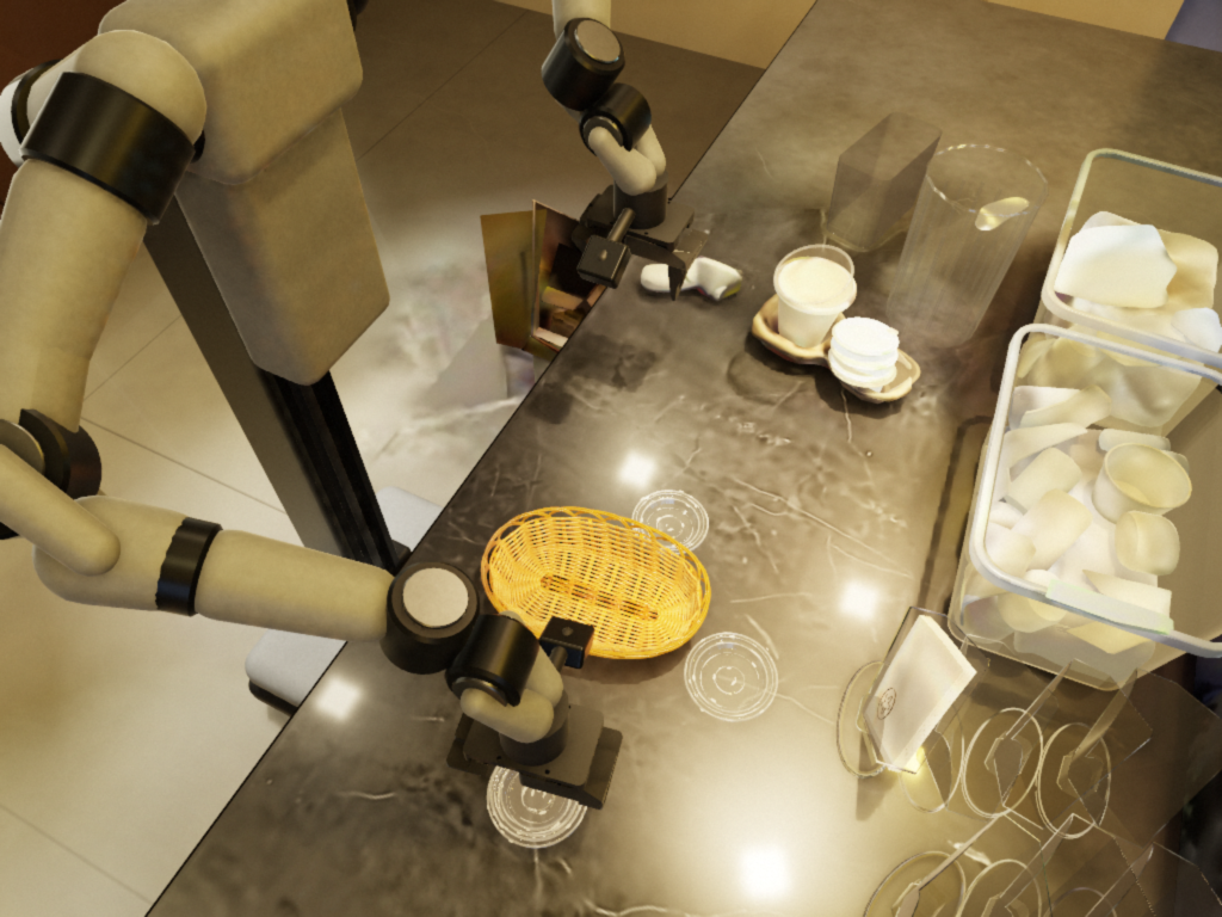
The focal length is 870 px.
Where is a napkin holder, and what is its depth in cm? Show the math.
Pixel: (863, 744)
Edge pixels: (851, 773), (953, 623)
Span in pixels = sqrt((953 - 851)**2 + (773 - 623)**2) = 181 px
Real span ~ 16.9 cm
Depth = focal length * real span / span in pixels = 870 * 16.9 / 181 = 81.2 cm
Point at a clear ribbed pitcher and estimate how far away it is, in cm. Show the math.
Pixel: (952, 245)
Edge pixels: (911, 218), (1008, 270)
Span in pixels = sqrt((1008 - 911)**2 + (270 - 218)**2) = 110 px
Real span ~ 13.2 cm
Depth = focal length * real span / span in pixels = 870 * 13.2 / 110 = 104.4 cm
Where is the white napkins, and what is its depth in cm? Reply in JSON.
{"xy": [920, 687], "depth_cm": 75.0}
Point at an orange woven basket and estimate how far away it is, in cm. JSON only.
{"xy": [519, 594], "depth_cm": 91.2}
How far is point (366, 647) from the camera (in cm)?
88.0
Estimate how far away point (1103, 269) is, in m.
1.063
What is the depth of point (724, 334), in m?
1.152
